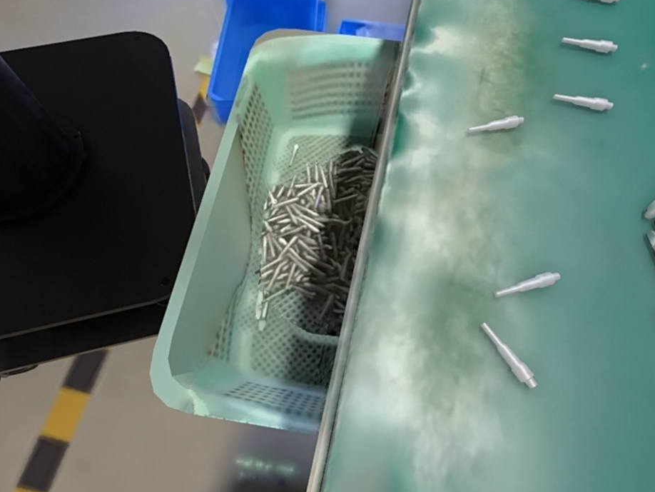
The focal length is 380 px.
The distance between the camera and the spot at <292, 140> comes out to 36.6 cm.
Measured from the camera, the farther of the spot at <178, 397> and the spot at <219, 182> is the spot at <219, 182>.
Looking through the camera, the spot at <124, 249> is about 53.4 cm away.
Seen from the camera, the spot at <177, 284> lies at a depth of 22.7 cm.
